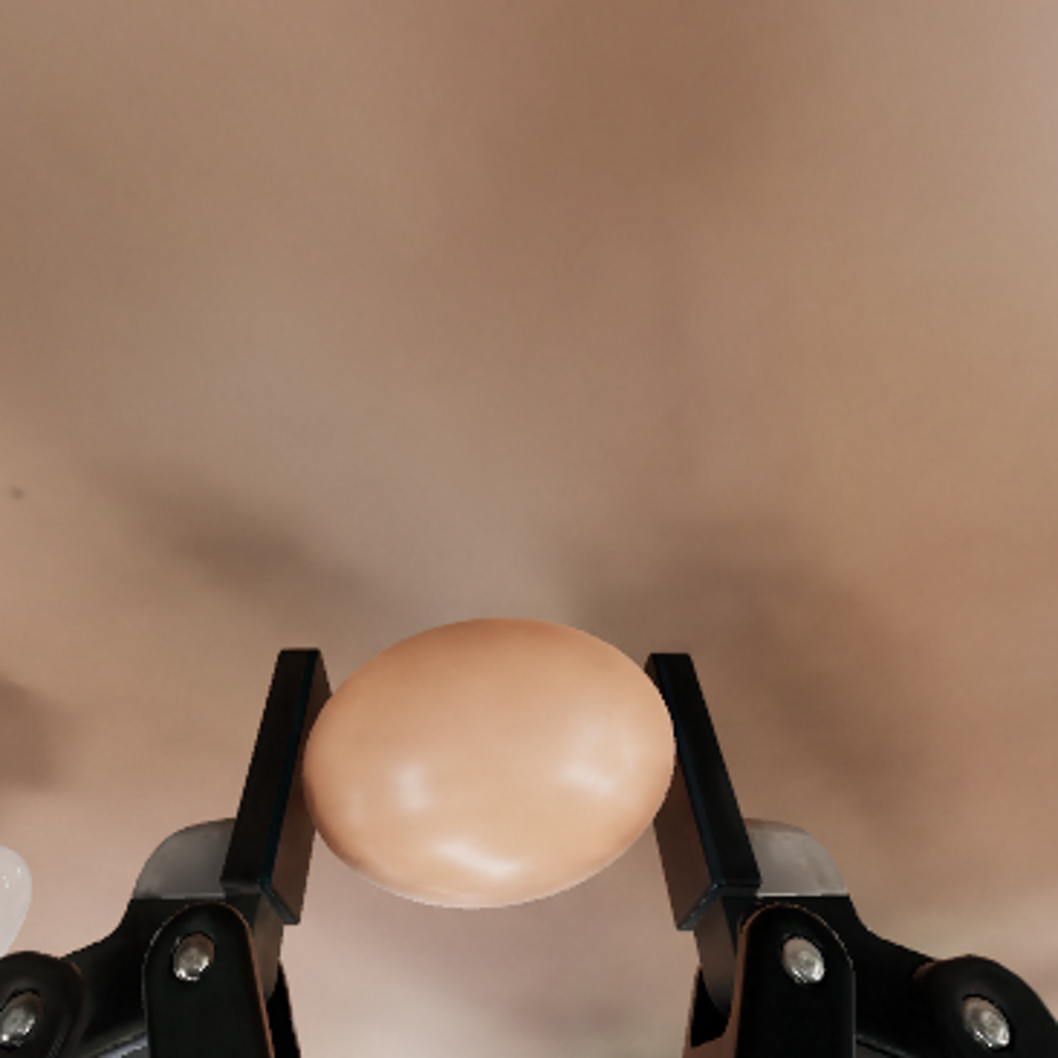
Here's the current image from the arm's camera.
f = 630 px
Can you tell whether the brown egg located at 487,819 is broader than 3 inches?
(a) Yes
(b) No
(b) No
